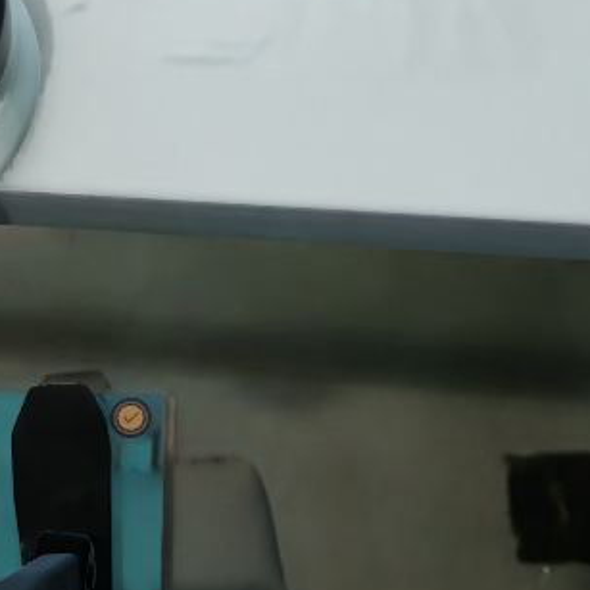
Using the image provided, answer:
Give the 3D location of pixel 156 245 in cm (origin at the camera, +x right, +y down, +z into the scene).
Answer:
(-13.7, -5.0, 112.9)

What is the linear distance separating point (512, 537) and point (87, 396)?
40.3 centimetres

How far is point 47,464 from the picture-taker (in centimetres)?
97.9

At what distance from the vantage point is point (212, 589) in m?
1.020

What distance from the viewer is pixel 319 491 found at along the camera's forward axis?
3.479 ft

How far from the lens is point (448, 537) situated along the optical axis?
3.470 ft

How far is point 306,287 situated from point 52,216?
784 mm

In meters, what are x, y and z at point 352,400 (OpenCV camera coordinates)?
(0.053, 0.100, 1.093)

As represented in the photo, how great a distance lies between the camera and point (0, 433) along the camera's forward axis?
100.8 centimetres

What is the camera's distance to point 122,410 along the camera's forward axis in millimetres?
1026

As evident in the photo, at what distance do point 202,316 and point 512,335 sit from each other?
0.978 feet

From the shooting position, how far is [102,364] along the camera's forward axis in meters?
1.081

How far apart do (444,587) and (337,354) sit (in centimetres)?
23.2

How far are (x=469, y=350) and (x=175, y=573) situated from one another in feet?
1.149

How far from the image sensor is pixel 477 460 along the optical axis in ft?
3.561

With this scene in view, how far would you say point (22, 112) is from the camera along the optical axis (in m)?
0.332

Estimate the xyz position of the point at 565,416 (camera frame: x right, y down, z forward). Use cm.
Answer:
(25.2, 11.3, 110.9)
